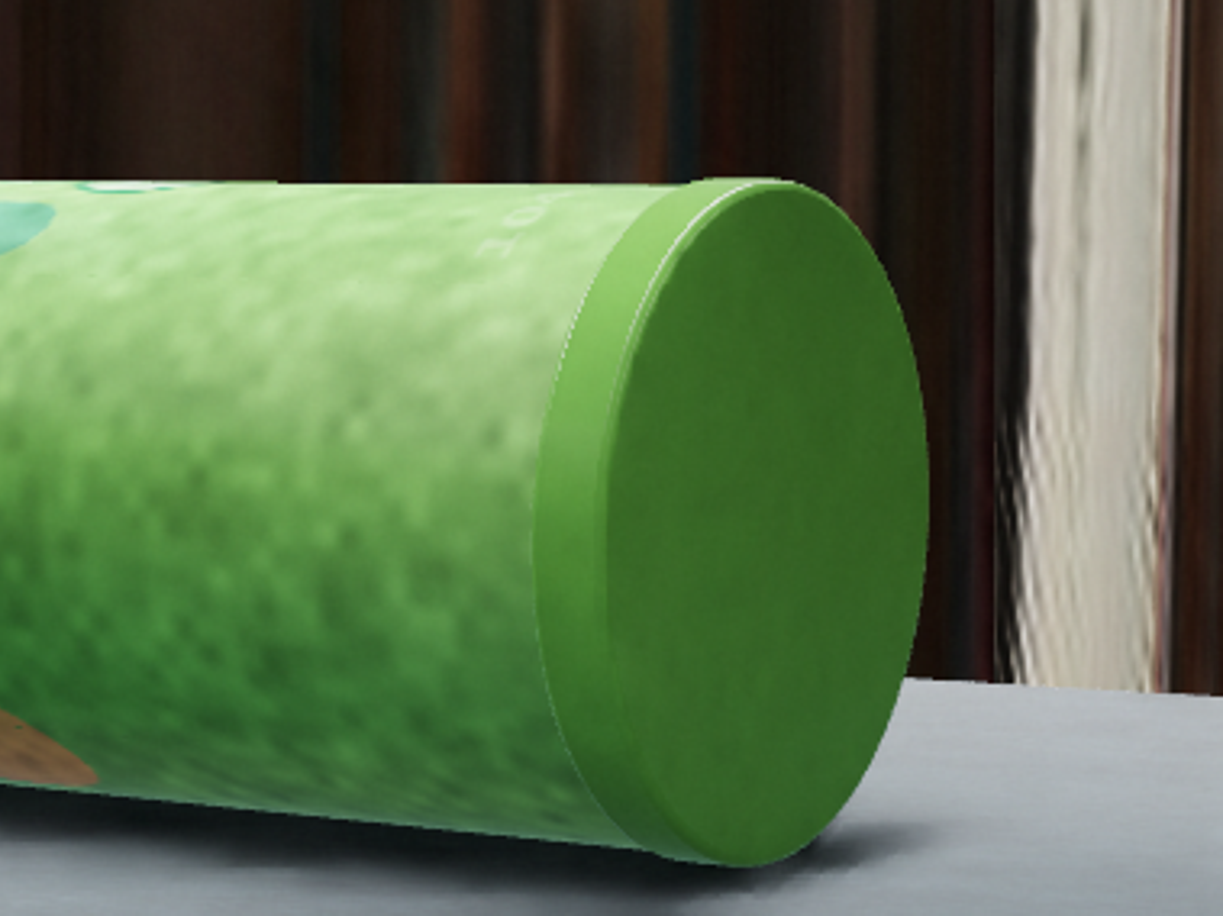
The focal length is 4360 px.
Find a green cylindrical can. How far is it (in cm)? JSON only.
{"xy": [279, 437], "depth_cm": 41.3}
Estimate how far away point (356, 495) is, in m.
0.407
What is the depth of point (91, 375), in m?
0.427
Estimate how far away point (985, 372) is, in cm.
112.1
